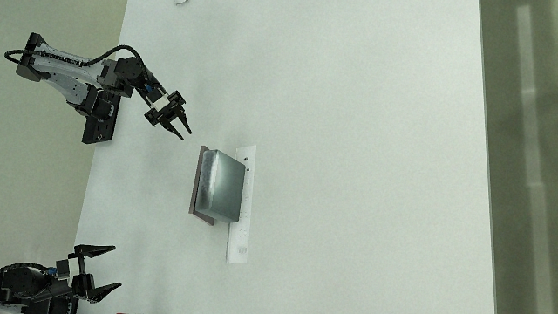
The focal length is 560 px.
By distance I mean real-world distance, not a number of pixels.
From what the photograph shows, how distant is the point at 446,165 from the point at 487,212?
0.13 meters

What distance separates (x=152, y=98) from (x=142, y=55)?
64.3cm

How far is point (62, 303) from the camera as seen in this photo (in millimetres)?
1572

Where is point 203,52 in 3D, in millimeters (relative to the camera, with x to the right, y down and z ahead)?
(-230, -317, 1703)

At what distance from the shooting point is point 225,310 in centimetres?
135.2

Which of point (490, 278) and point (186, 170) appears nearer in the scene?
point (490, 278)

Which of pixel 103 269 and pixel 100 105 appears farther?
pixel 100 105

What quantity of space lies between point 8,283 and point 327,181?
73.7cm

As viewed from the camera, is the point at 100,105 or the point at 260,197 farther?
the point at 100,105

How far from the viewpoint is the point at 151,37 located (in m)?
1.86

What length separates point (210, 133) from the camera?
157.5cm

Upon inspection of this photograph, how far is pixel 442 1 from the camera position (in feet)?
4.37

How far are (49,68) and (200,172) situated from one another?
0.46 meters

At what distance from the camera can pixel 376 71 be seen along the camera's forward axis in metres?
1.36

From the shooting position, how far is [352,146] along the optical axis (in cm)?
132.3

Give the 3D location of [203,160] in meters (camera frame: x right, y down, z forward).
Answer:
(-0.185, 0.007, 1.375)

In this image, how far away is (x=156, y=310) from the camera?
1461mm
